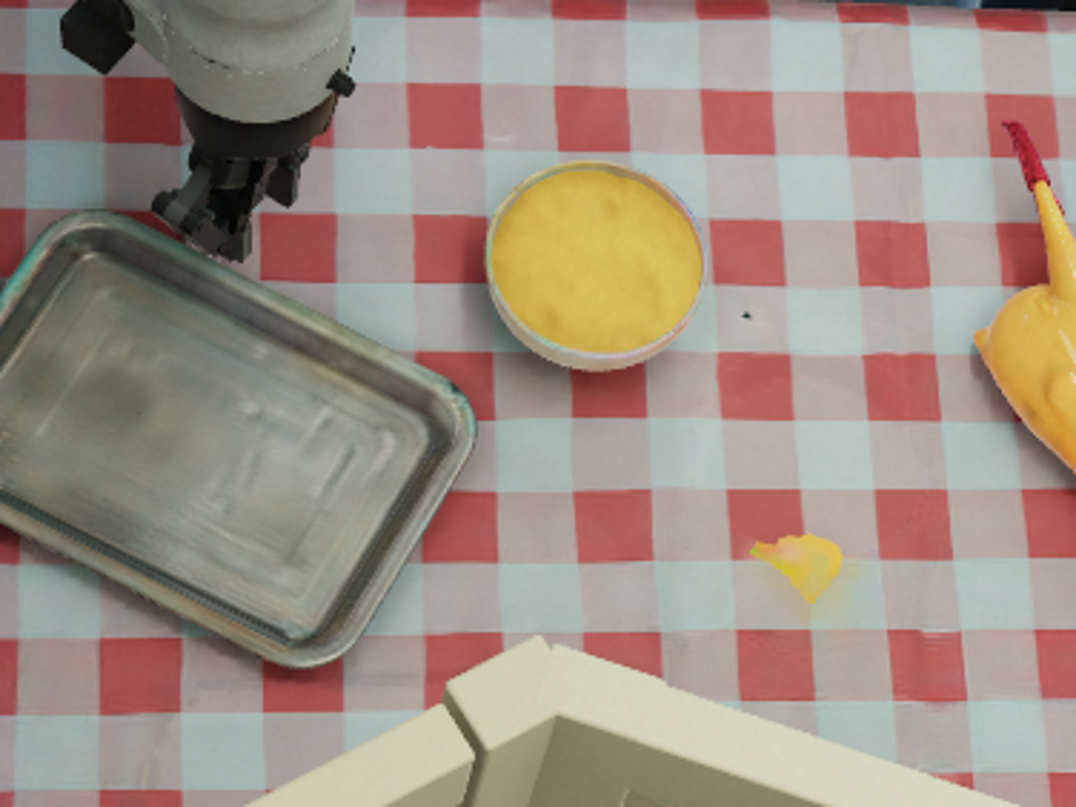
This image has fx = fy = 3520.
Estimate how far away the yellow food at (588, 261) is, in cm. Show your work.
True size ≈ 10.9 cm
Edges: (492, 261), (701, 261)
Apparent size = 701 − 492 = 209 px
Depth = focal length × true size ÷ apparent size = 3520 × 10.9 ÷ 209 = 183.6 cm
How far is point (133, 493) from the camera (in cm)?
178.8
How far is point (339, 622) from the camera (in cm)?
177.2
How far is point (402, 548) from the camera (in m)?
1.788
